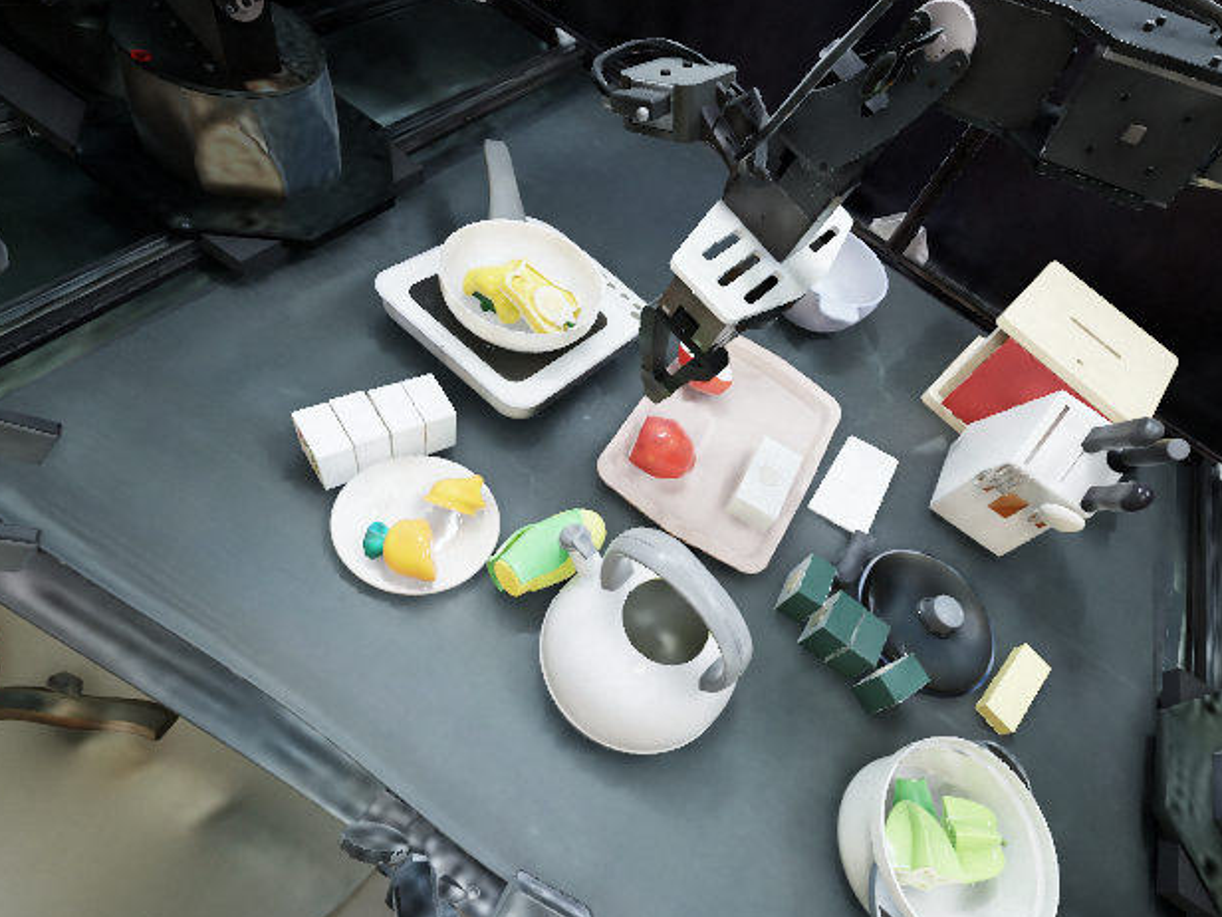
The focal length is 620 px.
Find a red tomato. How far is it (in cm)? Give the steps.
Location: (659, 449)
Opposite edges: (636, 435), (695, 464)
Size in the image = √((695 − 636)² + (464 − 435)²) = 66 px
Physical size ≈ 5.1 cm
Distance from the camera = focal length × physical size ÷ size in the image = 620 × 5.1 ÷ 66 = 47.9 cm
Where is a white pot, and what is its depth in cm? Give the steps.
Location: (967, 916)
Opposite edges: (857, 897), (1044, 819)
Size in the image = √((1044 − 857)² + (897 − 819)²) = 203 px
Physical size ≈ 12.4 cm
Distance from the camera = focal length × physical size ÷ size in the image = 620 × 12.4 ÷ 203 = 37.9 cm
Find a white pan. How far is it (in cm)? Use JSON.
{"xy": [500, 239], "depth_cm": 47.8}
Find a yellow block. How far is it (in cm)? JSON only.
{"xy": [1010, 703], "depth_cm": 46.3}
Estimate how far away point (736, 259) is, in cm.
31.4
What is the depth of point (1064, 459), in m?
0.45
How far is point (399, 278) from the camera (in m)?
0.45
